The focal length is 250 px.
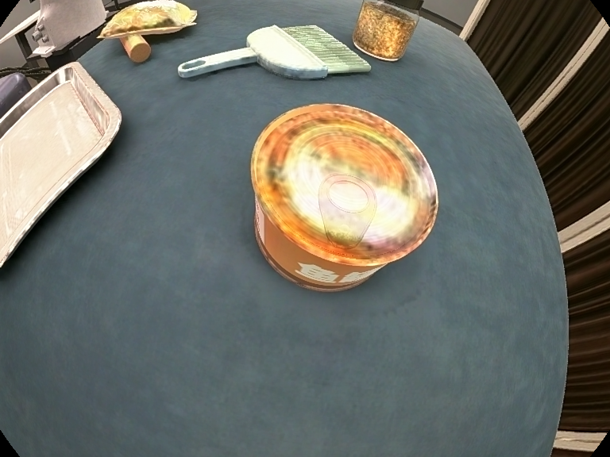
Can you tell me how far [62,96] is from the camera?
0.17 metres

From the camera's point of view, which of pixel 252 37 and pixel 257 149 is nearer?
pixel 257 149

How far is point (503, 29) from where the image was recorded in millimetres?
495

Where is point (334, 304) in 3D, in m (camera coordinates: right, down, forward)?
(0.016, 0.041, 0.132)

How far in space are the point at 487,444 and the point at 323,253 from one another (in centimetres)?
19.4

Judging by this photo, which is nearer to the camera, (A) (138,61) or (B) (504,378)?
(B) (504,378)

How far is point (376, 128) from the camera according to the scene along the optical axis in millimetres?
120

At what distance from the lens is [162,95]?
182mm

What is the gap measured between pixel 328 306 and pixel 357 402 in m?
0.06

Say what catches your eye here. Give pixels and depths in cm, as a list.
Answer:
- hand brush (314, 56): 20.9 cm
- long rod (133, 46): 18.1 cm
- spice jar (392, 33): 22.1 cm
- food packet (161, 19): 19.6 cm

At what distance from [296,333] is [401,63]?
1.116 feet

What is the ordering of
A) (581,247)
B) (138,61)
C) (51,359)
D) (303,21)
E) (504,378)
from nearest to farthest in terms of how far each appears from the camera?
(51,359) < (504,378) < (138,61) < (303,21) < (581,247)

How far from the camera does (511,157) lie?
0.23 meters

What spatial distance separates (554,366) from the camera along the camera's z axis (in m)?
0.13

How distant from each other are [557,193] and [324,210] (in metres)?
0.82

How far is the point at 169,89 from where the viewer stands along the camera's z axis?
0.19 meters

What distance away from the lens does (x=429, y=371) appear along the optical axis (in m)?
0.12

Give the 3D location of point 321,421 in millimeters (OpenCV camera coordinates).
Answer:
(8, 100, 104)
